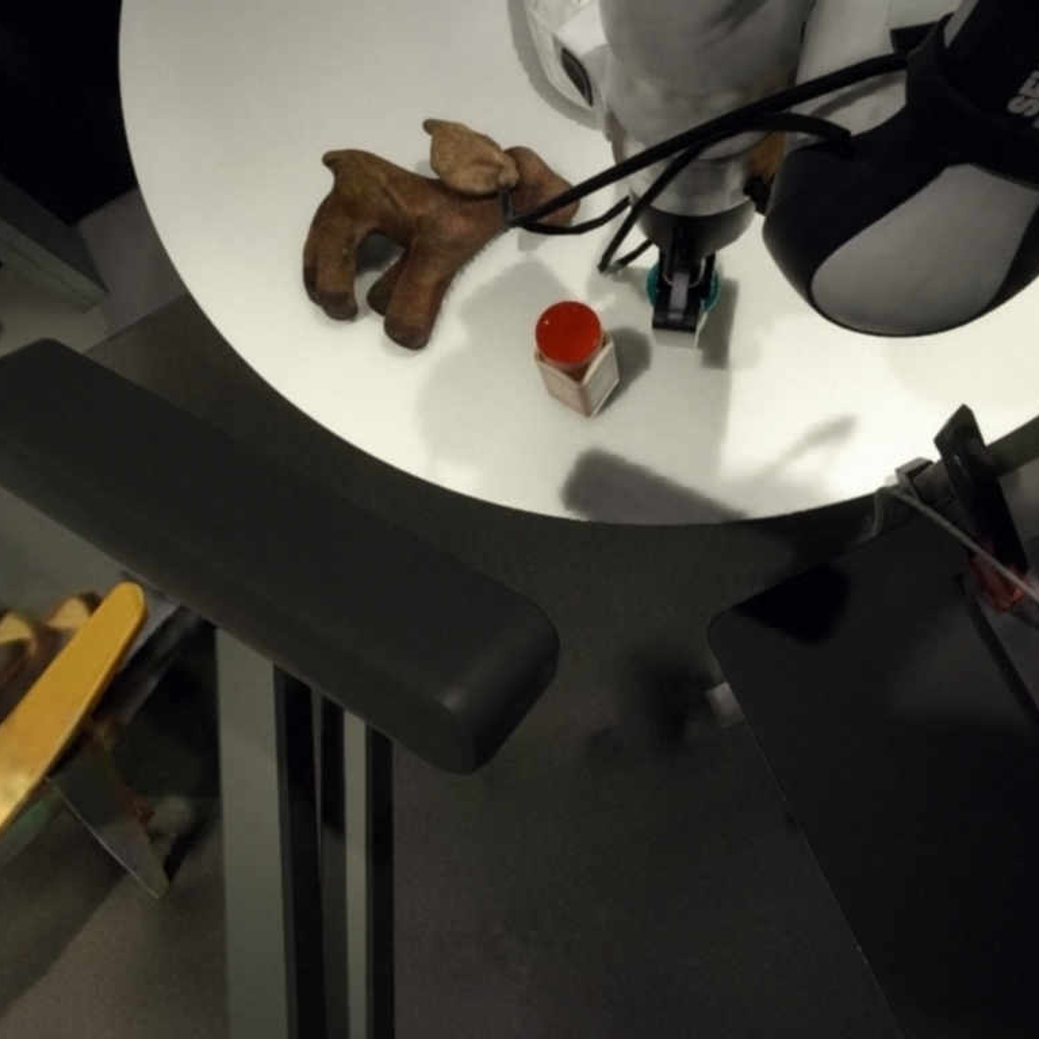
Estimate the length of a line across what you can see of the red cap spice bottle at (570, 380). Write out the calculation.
Actual size ≈ 5.5 cm
Edge pixels: (545, 387), (616, 368)
Size in the image = sqrt((616 - 545)^2 + (387 - 368)^2) = 73 px
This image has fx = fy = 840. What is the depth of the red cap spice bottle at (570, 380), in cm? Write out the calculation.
Distance = focal length * actual size / size in the image = 840 * 5.5 / 73 = 63.3 cm
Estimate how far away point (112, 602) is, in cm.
86.0
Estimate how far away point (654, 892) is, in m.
1.260
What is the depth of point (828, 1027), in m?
1.199
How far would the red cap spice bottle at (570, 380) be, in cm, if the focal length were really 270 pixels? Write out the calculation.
Distance = focal length * actual size / size in the image = 270 * 5.5 / 73 = 20.3 cm
